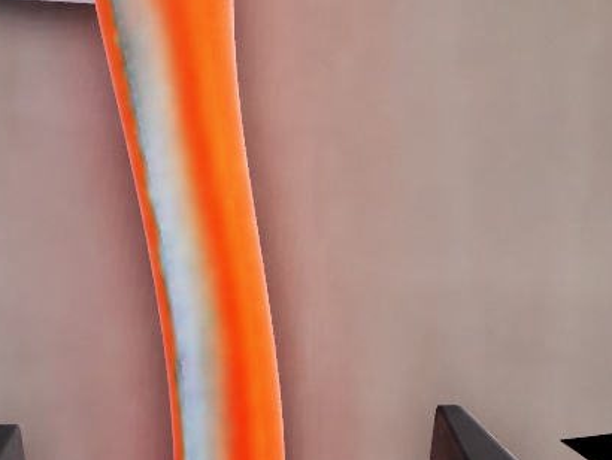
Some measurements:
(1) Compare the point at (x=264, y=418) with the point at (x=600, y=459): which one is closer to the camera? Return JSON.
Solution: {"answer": "point at (x=600, y=459)"}
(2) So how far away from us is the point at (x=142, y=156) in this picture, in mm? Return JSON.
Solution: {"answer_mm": 142}
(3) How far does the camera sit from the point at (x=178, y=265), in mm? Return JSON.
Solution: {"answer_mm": 140}
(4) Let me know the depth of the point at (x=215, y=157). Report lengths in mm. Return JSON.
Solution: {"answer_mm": 141}
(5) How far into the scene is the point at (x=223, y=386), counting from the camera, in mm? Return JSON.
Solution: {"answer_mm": 138}
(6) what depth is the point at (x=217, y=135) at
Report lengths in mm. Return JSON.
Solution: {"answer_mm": 141}
